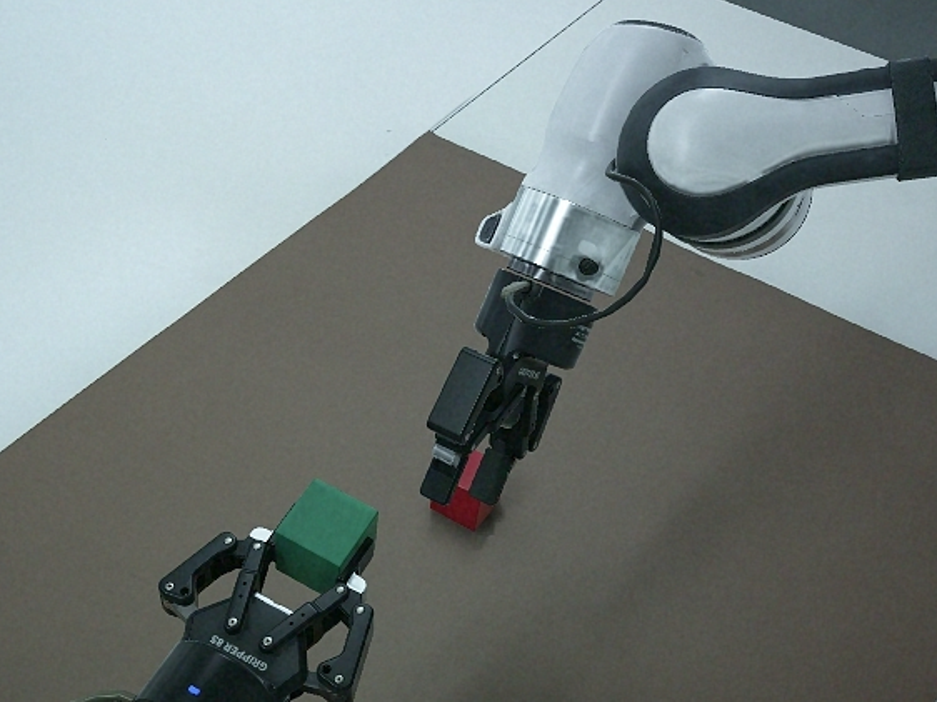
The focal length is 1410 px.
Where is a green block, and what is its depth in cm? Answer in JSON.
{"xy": [309, 546], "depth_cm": 87.8}
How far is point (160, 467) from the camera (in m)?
1.322
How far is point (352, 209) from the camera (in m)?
1.637
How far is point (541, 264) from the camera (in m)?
0.925
